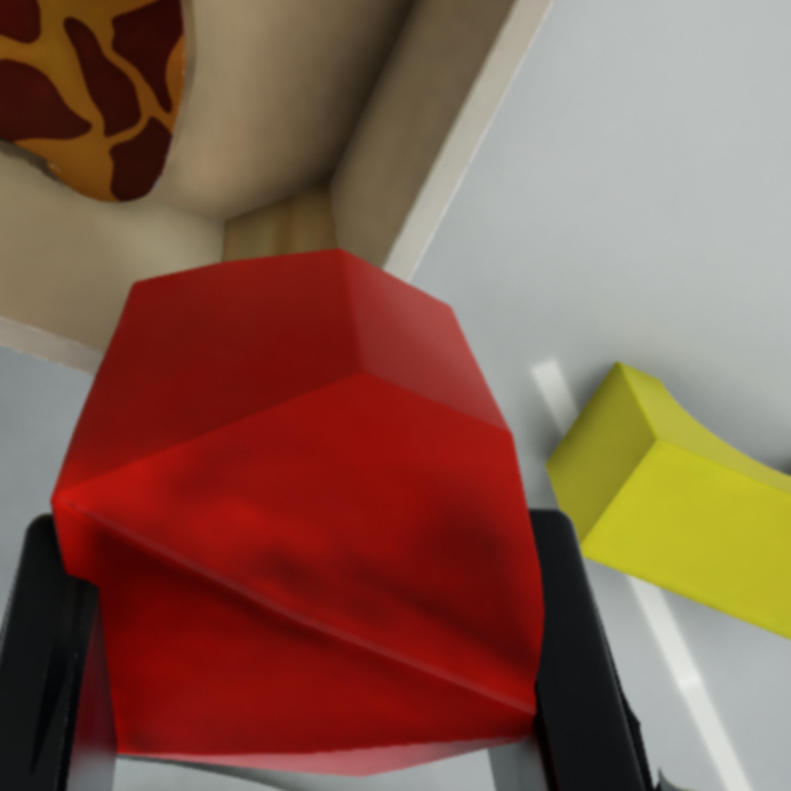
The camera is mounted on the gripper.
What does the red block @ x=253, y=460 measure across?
3.9 centimetres
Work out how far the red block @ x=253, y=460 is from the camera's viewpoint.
9.9 centimetres
